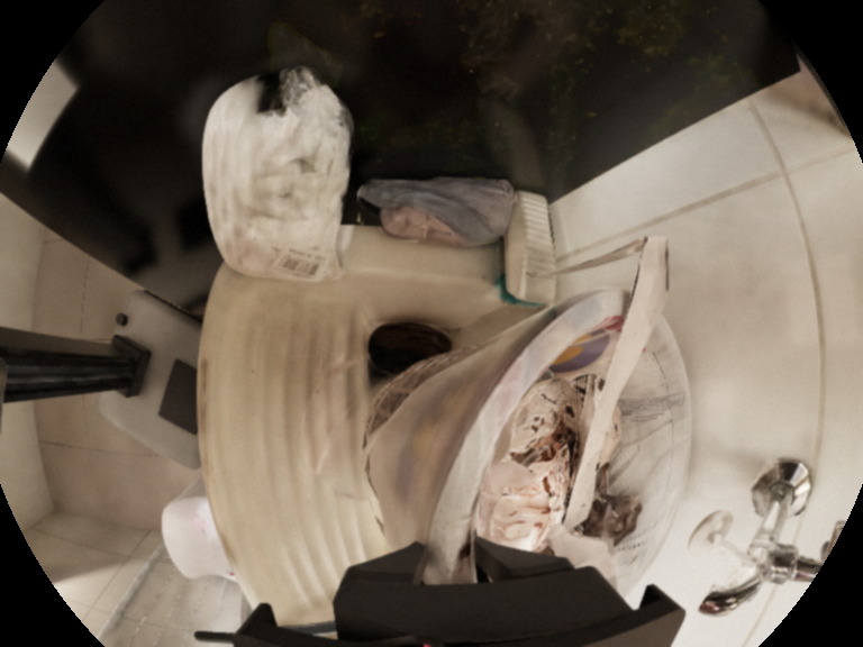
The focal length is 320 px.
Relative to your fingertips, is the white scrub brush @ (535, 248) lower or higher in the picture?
higher

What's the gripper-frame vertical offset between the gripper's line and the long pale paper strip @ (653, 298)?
12.9 centimeters up

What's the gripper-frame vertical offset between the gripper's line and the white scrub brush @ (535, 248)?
21.5 centimeters up

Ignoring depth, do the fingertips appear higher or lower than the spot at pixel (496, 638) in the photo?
higher

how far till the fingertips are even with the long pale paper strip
about 1.9 centimeters

